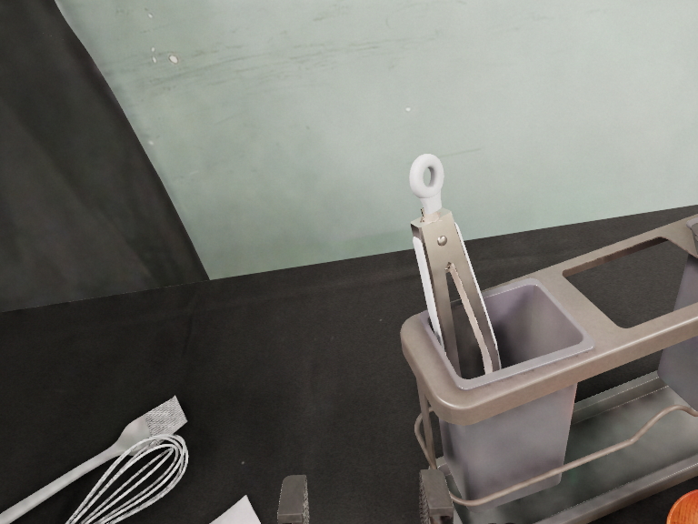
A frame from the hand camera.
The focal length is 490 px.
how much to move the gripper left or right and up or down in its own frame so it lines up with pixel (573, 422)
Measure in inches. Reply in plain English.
The alignment correction needed for pixel (573, 422) in the end effector's frame is 6 in right and 3 in down.

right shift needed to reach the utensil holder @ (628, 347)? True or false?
true

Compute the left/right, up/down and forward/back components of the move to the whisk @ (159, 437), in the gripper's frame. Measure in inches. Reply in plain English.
The hand-frame displacement from the fingertips to the whisk @ (159, 437) is 6 in left, 4 in down and 7 in forward.

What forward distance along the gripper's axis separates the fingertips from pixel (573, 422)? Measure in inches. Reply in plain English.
Approximately 6 in.

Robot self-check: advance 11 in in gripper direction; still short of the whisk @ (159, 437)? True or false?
false

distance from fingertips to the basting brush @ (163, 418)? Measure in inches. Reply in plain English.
12 in away.

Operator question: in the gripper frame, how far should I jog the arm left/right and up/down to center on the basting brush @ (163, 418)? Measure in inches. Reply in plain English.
Move the gripper 6 in left and 5 in down.

